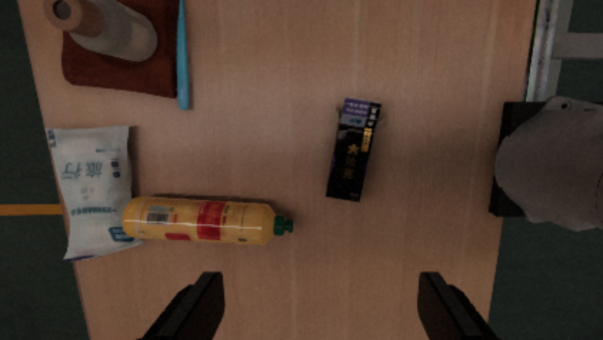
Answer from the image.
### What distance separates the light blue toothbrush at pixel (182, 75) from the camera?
403 millimetres

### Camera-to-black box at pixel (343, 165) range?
391 millimetres

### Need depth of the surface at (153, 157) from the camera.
443 millimetres

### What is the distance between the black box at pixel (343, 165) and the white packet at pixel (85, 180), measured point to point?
361 millimetres

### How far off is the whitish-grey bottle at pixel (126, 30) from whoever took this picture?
340 millimetres

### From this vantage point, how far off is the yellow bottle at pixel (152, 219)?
400 millimetres

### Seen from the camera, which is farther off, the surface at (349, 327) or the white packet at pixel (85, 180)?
The surface at (349, 327)

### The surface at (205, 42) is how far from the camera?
401 millimetres

